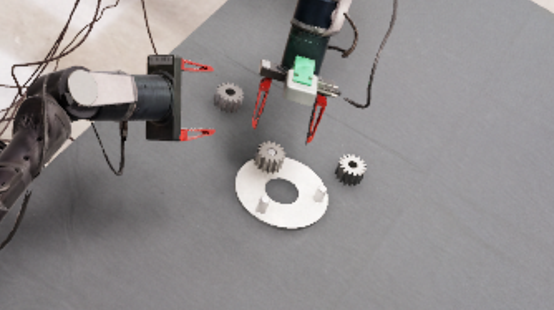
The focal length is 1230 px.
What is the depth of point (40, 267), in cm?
157.9
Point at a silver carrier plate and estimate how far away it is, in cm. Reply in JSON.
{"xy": [294, 214], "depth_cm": 176.0}
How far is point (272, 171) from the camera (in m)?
1.798
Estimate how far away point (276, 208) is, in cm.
175.8
